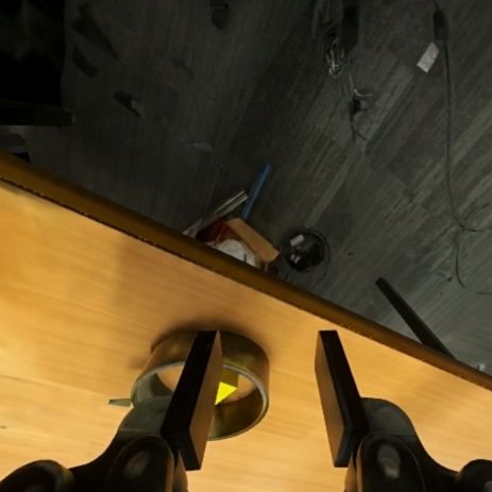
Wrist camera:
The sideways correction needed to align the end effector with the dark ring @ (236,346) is 0.020 m left.
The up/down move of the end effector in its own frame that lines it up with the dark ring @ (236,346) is 0.037 m down.
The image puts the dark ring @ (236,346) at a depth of 0.143 m.
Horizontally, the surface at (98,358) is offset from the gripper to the left.
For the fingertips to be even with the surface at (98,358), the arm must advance 0.041 m.
